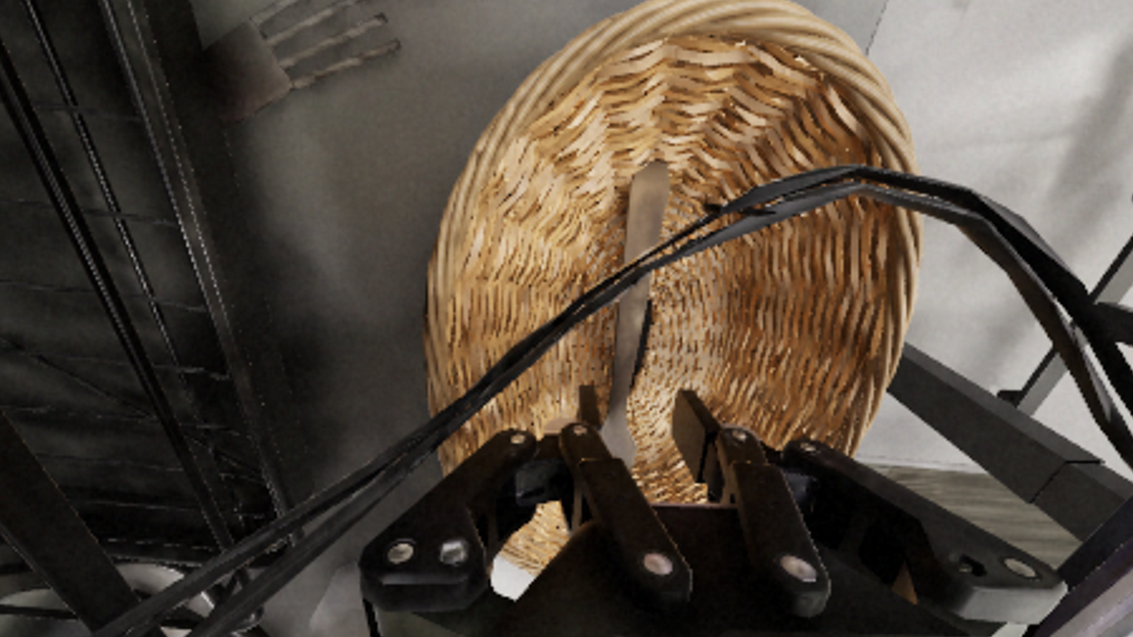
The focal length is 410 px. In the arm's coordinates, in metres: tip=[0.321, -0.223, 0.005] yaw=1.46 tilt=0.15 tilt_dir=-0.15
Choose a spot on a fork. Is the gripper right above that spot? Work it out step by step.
Fork: at (248, 71)
Spot straight below the gripper: (627, 386)
Error right in the image ~ -0.141 m
Error up in the image ~ 0.110 m
Image right, in the arm's axes = (cos(yaw), sin(yaw)) = (cos(1.46), sin(1.46)) = (0.111, 0.994)
Image up, in the arm's axes = (-sin(yaw), cos(yaw)) = (-0.994, 0.111)
Move = error right * image right + error up * image up = -0.141 * (0.111, 0.994) + 0.110 * (-0.994, 0.111) = (-0.125, -0.128) m
Target = tip + move = (0.321, -0.223) + (-0.125, -0.128) = (0.196, -0.351) m
Distance to move = sqrt((-0.125)**2 + (-0.128)**2) = 0.179 m
Lined up (within 0.02 m)? 0.179 >= 0.02, so no
